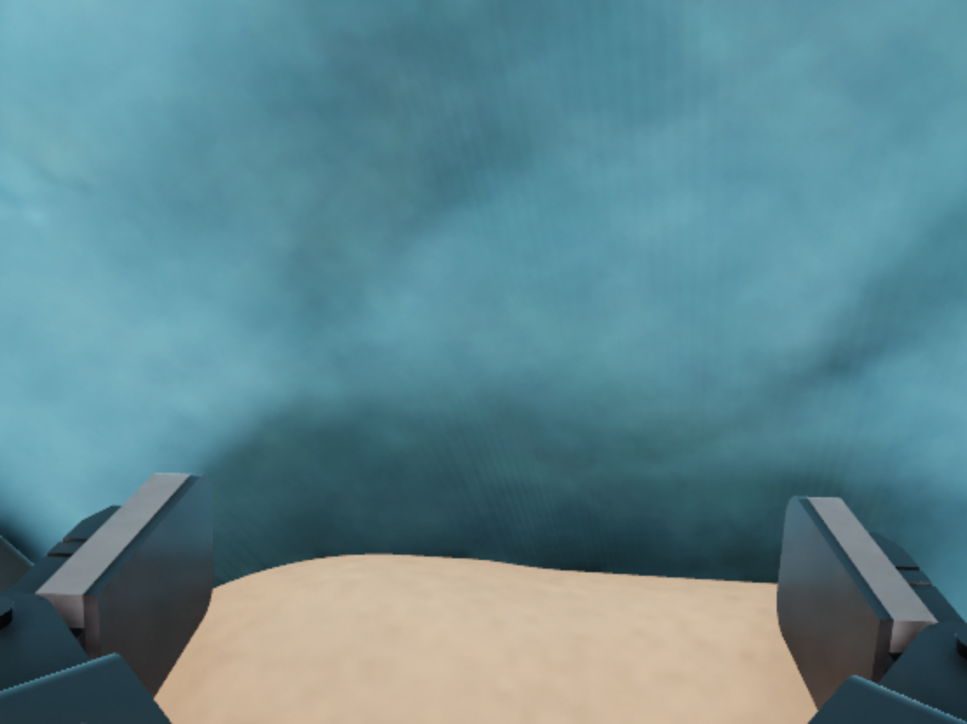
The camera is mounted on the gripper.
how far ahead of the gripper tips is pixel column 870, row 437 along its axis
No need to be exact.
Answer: About 3 cm
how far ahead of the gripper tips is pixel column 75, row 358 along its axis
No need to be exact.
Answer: About 3 cm
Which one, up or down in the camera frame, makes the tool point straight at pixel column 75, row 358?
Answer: Up
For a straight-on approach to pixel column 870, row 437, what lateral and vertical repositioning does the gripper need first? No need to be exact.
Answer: Right by 7 cm, then up by 0 cm
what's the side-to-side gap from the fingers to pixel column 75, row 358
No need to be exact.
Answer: Left by 8 cm
